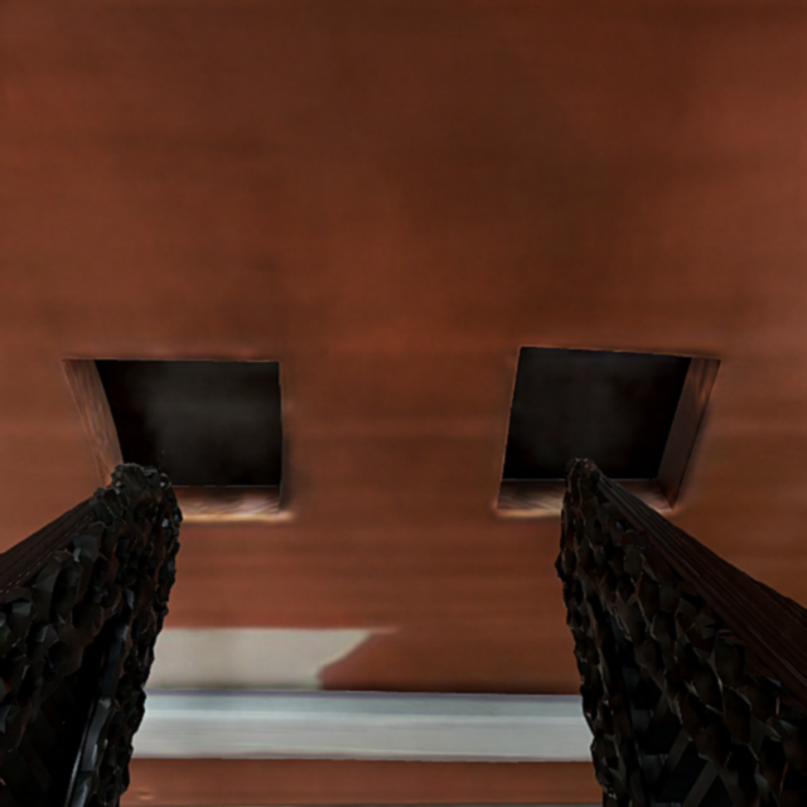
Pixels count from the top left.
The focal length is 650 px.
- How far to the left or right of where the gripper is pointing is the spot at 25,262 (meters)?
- Probably 0.048 meters left.
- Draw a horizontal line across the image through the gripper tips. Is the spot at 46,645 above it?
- No.
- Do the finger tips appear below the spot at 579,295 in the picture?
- Yes.
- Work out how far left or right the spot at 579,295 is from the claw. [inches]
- Best guess: 1.3 inches right.
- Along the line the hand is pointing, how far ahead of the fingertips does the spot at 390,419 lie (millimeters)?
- The spot at 390,419: 13 millimeters.
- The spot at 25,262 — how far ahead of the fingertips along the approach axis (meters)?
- 0.014 meters or so.
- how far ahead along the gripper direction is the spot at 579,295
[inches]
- About 0.5 inches along the axis.
